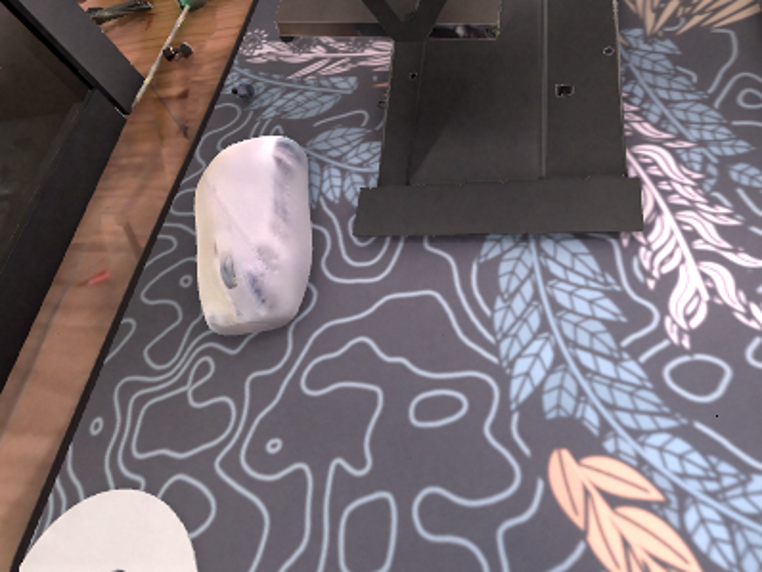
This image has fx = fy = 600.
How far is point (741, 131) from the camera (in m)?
0.28
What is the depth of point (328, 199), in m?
0.33
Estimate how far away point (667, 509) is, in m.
0.21
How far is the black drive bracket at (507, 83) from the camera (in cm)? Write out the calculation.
True size ≈ 13.1 cm
Opposite edges: (387, 86), (622, 82)
Size in pixels = √((622 − 387)² + (86 − 82)²) = 235 px
Depth = focal length × true size / size in pixels = 600 × 13.1 / 235 = 33.4 cm
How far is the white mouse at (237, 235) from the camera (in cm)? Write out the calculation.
True size ≈ 5.7 cm
Opposite edges: (197, 237), (311, 233)
Size in pixels = √((311 − 197)² + (237 − 233)²) = 114 px
Depth = focal length × true size / size in pixels = 600 × 5.7 / 114 = 30.0 cm
